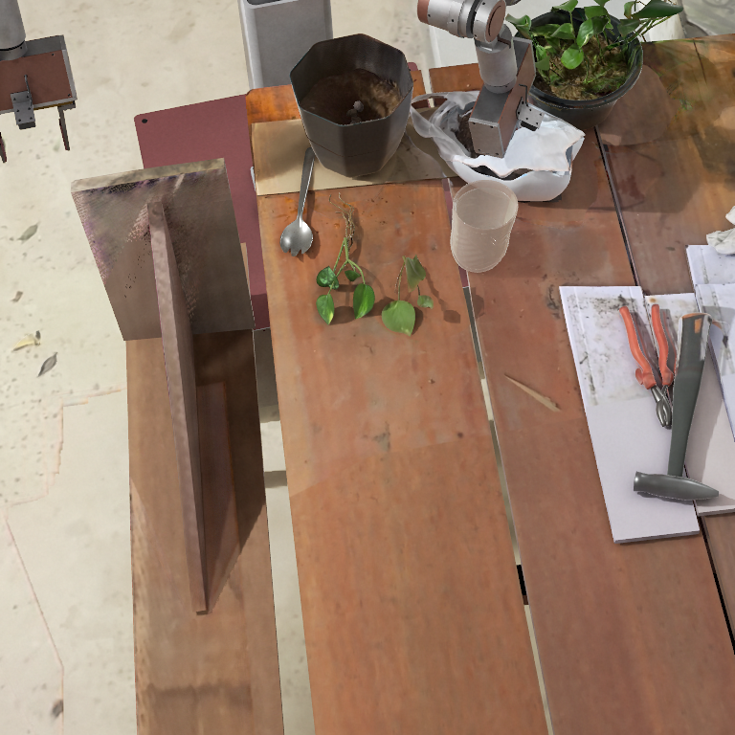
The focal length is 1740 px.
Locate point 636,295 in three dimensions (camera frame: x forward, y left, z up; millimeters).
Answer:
(2491, -386, 104)

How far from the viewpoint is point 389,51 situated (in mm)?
2593

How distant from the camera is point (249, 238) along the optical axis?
128.59 inches

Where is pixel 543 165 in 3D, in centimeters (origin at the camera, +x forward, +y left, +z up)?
(251.5, -25.4, 29.3)

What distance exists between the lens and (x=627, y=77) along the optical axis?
2.65 metres

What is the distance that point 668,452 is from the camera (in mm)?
2341

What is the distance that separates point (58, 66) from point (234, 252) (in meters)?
0.49

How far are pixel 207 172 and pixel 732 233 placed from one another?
78.9cm

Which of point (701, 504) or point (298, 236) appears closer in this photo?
point (701, 504)

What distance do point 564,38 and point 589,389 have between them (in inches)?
21.70

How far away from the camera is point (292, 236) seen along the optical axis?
258.5 centimetres

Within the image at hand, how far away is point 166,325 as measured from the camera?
8.741ft

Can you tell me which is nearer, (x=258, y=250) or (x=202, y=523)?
(x=202, y=523)

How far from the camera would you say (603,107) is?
8.632 ft

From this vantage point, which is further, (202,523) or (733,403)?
(202,523)

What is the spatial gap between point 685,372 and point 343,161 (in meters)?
0.60

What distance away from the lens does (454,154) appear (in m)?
2.59
